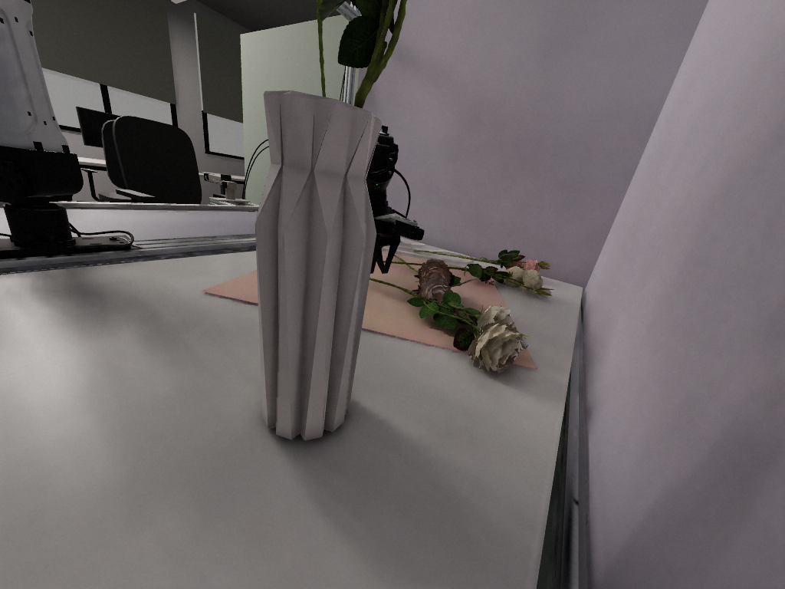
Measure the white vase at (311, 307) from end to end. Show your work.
Real size: about 23.5 cm
Edges: (305, 440), (322, 96)
Size in pixels = sqrt((322 - 305)^2 + (440 - 96)^2) = 344 px
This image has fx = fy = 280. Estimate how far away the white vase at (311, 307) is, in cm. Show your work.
Depth = focal length * real size / size in pixels = 280 * 23.5 / 344 = 19.1 cm
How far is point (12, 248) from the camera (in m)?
0.42
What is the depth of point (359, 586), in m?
0.15
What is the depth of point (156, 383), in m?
0.26
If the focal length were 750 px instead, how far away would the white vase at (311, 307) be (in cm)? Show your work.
Depth = focal length * real size / size in pixels = 750 * 23.5 / 344 = 51.2 cm
